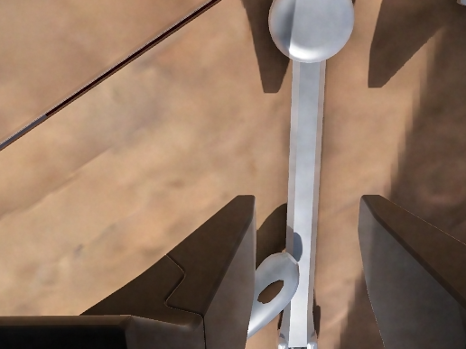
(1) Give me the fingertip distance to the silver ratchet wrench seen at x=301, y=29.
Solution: about 44 mm
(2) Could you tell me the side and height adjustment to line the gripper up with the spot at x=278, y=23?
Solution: 6 mm left / 40 mm up
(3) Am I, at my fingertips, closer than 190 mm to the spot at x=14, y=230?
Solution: yes
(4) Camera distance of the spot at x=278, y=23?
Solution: about 117 mm
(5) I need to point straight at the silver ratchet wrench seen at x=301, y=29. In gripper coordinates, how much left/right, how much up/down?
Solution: 1 mm left / 38 mm up
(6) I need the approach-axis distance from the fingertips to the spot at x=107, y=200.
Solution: about 25 mm
